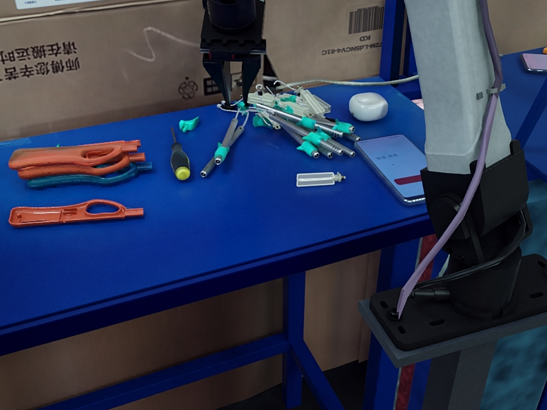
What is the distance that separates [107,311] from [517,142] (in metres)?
0.419

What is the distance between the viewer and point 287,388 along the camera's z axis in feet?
4.623

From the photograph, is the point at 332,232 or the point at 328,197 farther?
the point at 328,197

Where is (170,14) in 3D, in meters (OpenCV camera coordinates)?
(-0.145, -0.269, 0.921)

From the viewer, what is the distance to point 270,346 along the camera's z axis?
131.8 cm

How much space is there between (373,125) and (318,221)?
259 mm

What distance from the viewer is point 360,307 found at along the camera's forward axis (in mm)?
635

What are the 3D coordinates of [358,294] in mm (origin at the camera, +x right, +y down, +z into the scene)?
(186, 197, 1436)

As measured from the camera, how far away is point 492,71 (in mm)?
537

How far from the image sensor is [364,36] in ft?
3.554

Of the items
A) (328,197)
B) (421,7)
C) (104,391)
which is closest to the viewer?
(421,7)

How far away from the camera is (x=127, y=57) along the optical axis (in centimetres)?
93.5

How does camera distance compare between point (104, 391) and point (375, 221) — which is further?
point (104, 391)

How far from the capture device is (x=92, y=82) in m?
0.938

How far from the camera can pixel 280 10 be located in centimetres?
100.3

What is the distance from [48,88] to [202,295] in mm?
420

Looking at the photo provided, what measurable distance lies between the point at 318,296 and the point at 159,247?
0.719 m
